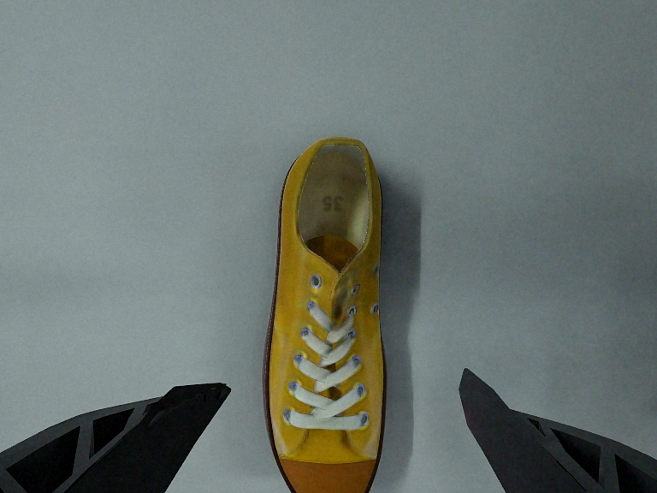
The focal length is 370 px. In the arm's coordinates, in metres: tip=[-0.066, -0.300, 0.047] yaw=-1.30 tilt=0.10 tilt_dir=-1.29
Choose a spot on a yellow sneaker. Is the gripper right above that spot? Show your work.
Yellow sneaker: pixel (308, 391)
Going straight down, the gripper lands at: (329, 320)
Error right in the image ≈ -0.011 m
Error up in the image ≈ -0.046 m
Image right, in the arm's axes = (cos(yaw), sin(yaw)) = (cos(-1.30), sin(-1.30)) = (0.267, -0.964)
Image up, in the arm's axes = (-sin(yaw), cos(yaw)) = (0.964, 0.267)
Move = error right × image right + error up × image up = -0.011 × (0.267, -0.964) + (-0.046) × (0.964, 0.267) = (-0.047, -0.002) m
New position = tip + move = (-0.066, -0.300) + (-0.047, -0.002) = (-0.113, -0.302) m
Length of the move = √((-0.047)² + (-0.002)²) = 0.047 m
Lined up (within 0.02 m)? 0.047 ≥ 0.02, so no
